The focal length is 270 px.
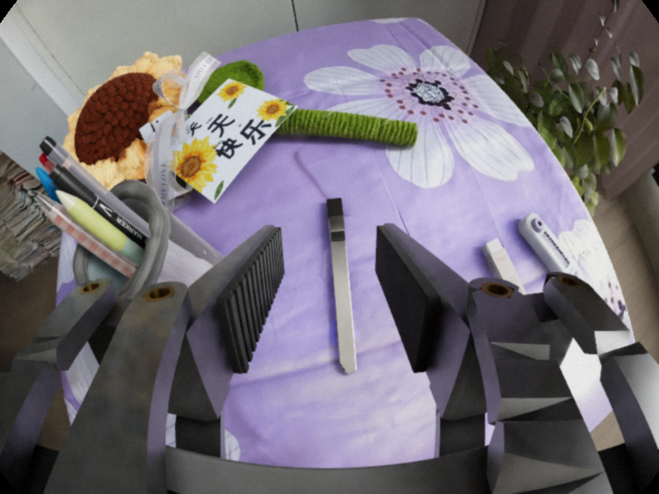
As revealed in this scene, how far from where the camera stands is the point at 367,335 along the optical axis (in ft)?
0.589

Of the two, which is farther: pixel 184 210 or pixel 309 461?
pixel 184 210

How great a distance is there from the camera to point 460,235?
199 millimetres

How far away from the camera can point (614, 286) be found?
0.547 feet

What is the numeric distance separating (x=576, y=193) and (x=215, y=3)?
26.55 inches

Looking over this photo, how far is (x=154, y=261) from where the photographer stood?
10.0 cm

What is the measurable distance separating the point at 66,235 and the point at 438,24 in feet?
3.020

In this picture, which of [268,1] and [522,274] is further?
[268,1]

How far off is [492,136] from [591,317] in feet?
0.893

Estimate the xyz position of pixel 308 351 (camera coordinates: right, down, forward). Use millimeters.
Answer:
(-14, 72, 179)

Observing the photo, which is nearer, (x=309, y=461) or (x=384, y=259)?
(x=384, y=259)

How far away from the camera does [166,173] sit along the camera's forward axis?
0.185m

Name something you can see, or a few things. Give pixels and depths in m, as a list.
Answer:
- knitted sunflower (130, 127): 0.209 m
- leafy houseplant (543, 115): 0.313 m
- silver utility knife (340, 297): 0.186 m

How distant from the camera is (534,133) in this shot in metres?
0.234

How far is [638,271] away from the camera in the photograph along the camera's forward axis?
602mm

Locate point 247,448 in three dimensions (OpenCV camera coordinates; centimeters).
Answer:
(-5.9, 14.6, 15.5)

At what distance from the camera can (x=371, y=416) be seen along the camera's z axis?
160 mm

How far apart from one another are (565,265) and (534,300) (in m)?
0.202
